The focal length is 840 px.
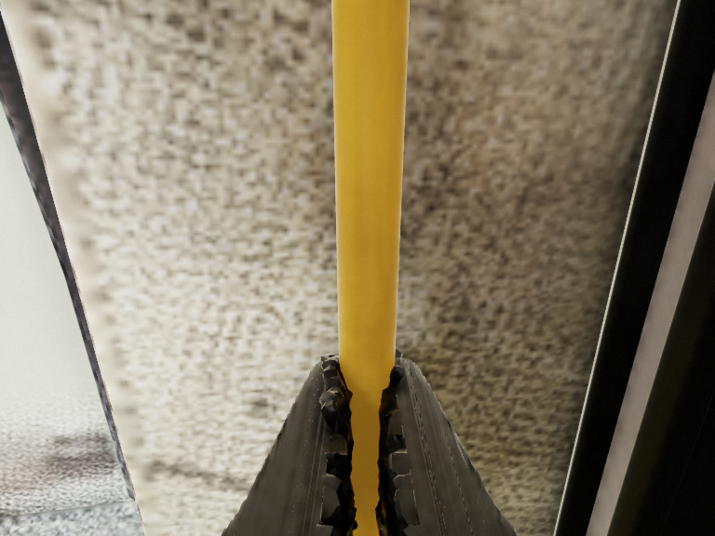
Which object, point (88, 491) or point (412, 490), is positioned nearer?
point (412, 490)

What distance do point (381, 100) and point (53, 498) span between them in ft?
0.921

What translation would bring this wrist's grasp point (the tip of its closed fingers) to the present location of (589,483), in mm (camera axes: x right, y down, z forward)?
(40, 22, 38)

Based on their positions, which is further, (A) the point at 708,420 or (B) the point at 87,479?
(B) the point at 87,479

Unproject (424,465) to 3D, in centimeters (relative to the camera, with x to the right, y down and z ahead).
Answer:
(0.6, 1.9, 8.0)

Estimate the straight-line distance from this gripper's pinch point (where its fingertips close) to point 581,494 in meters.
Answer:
0.062

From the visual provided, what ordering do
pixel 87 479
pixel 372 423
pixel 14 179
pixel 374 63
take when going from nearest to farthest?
pixel 374 63, pixel 372 423, pixel 14 179, pixel 87 479

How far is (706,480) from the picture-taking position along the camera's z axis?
0.433 feet

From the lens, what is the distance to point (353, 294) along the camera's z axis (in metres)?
0.086

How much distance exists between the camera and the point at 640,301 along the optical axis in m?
0.120

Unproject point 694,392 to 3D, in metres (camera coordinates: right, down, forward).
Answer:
(0.043, 0.016, 0.108)

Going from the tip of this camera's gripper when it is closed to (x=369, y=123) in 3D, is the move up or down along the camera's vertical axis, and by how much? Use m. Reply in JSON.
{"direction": "up", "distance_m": 0.028}

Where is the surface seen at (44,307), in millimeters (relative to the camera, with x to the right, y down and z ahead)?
(-94, 12, 252)

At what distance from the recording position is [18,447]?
11.35 inches

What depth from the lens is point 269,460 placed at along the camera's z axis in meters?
0.081

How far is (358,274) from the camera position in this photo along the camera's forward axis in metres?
0.084

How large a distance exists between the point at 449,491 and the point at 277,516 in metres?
0.015

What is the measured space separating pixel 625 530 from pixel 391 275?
0.233 ft

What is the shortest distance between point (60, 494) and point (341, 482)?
0.858 ft

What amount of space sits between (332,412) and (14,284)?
0.187 meters

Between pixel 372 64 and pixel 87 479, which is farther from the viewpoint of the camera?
pixel 87 479

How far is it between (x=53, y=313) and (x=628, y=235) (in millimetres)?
191

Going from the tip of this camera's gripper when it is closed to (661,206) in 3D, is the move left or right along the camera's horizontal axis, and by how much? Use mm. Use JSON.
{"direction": "right", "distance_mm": 38}

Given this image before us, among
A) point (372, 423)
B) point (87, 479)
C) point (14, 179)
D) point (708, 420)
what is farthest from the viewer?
point (87, 479)

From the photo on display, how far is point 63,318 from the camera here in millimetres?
256

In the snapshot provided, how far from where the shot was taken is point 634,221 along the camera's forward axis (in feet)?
0.367

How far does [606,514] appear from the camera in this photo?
144 mm
